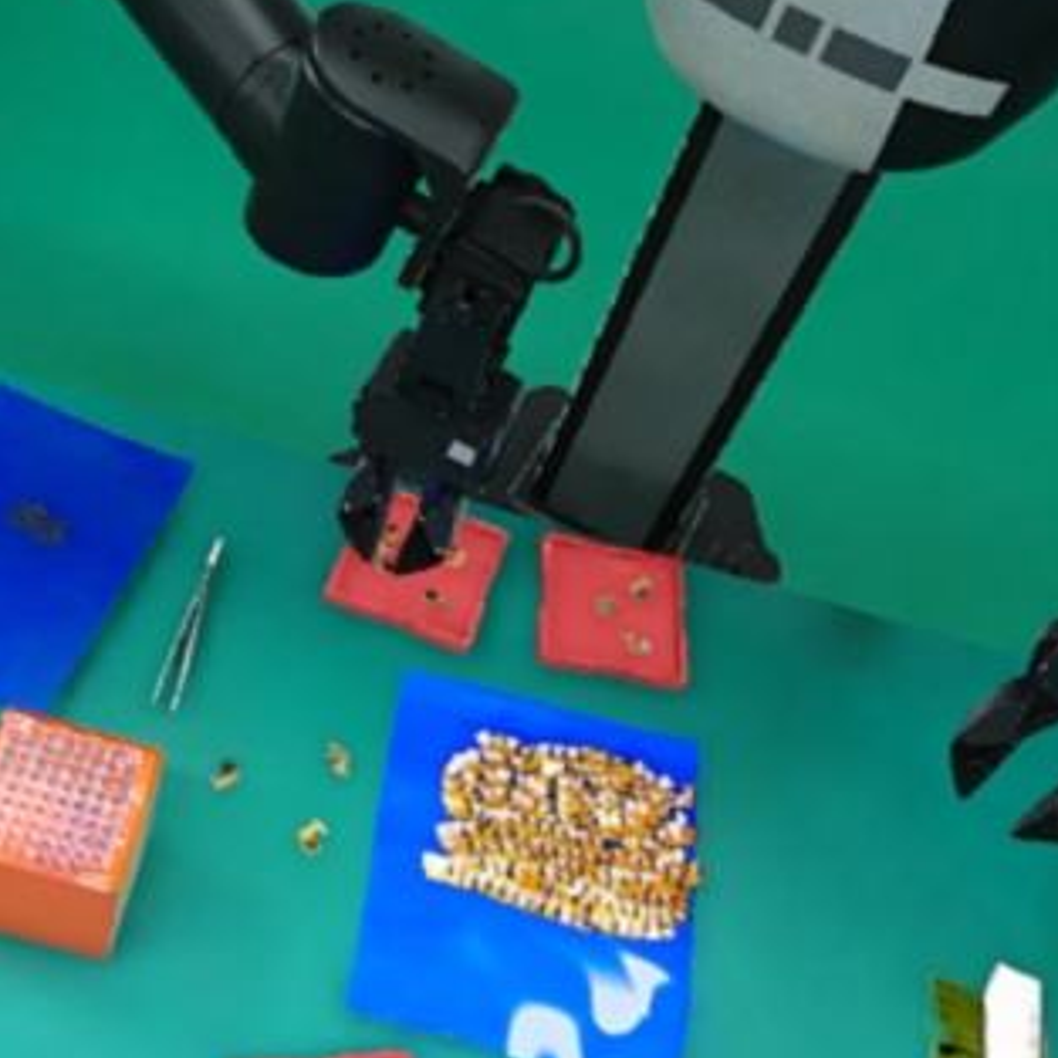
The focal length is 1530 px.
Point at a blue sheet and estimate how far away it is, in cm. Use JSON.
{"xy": [539, 965], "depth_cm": 85.5}
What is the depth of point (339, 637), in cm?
96.4
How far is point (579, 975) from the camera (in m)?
0.857
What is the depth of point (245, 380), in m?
2.099
